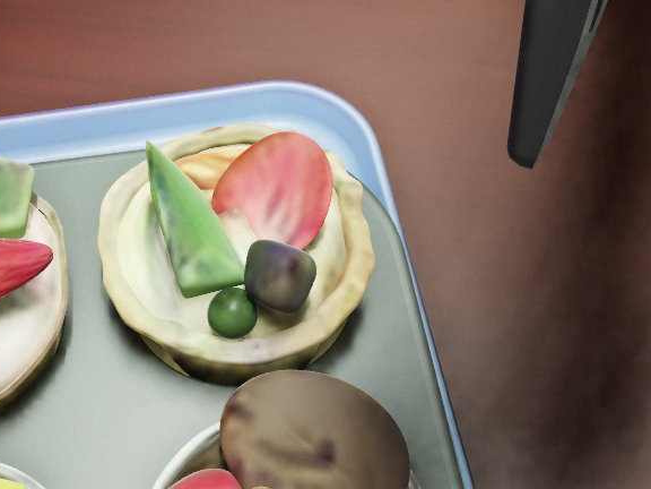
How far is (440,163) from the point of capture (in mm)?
395

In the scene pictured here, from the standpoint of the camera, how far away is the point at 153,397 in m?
0.315

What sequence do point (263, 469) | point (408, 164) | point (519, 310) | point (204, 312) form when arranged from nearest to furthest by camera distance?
point (263, 469) < point (204, 312) < point (519, 310) < point (408, 164)

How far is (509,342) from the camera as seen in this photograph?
0.361 m

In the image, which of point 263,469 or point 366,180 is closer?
point 263,469

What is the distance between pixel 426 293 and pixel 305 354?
56mm

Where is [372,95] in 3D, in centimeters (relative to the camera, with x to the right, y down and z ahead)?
(1.7, -5.3, 40.9)

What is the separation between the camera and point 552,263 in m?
0.376

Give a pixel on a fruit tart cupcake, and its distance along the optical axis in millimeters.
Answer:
(190, 234), 293 millimeters

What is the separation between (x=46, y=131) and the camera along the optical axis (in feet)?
1.260

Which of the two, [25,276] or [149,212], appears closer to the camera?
[25,276]

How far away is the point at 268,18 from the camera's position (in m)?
0.426

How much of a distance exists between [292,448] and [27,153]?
167 millimetres

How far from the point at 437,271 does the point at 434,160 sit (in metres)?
0.044

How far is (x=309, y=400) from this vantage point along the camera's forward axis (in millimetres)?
274

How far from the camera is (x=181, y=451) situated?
29.1 centimetres

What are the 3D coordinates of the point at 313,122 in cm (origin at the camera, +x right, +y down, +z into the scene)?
(-0.4, -4.2, 39.6)

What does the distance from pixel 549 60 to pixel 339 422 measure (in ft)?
0.544
